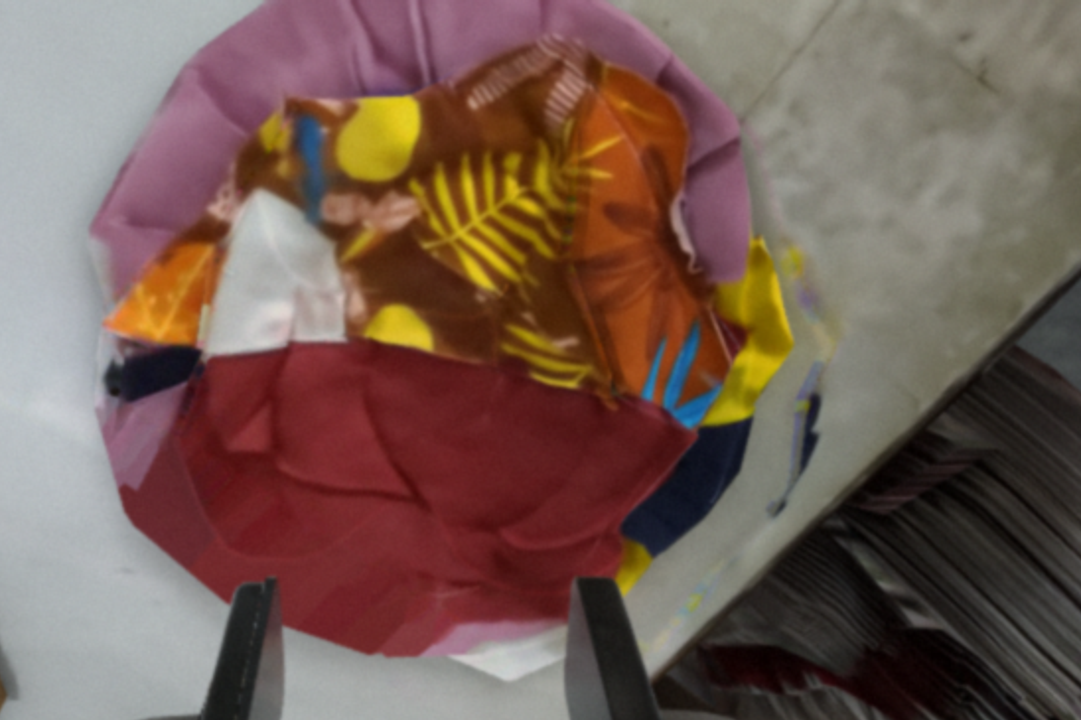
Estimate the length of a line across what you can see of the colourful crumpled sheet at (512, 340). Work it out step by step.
True span ≈ 20.6 cm
Edges: (98, 340), (792, 340)
Apparent span = 792 − 98 = 694 px
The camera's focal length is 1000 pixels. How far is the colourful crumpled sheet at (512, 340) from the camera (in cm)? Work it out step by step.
Depth = focal length × true span ÷ apparent span = 1000 × 20.6 ÷ 694 = 29.7 cm
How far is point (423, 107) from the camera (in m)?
0.255
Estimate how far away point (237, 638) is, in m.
0.132
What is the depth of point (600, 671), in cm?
12.5
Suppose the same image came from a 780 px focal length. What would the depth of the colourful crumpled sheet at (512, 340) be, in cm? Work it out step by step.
Depth = focal length × true span ÷ apparent span = 780 × 20.6 ÷ 694 = 23.2 cm
